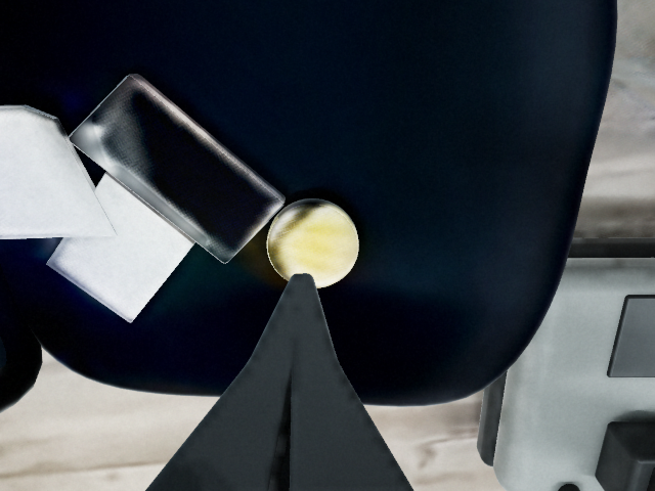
Is the separation between pixel (449, 161) and the camera under 20 cm? Yes or no?
Answer: No.
How far is the black phone @ (148, 134) from me, looking through this camera in centimeters? Roughly is fine.
Answer: I'd estimate 38 cm.
how far is the black phone @ (148, 134) from pixel (9, 77) in real life
(Unit: centimeters) Roughly is fine.
Answer: Around 12 cm.
Estimate the distance between the camera and pixel (539, 179). (Unit: centimeters) Roughly is fine.
Answer: About 41 cm.
What distance is there between pixel (94, 0) and pixel (635, 240) in centimeters? Roughly is fine.
Answer: Straight line: 87 cm.
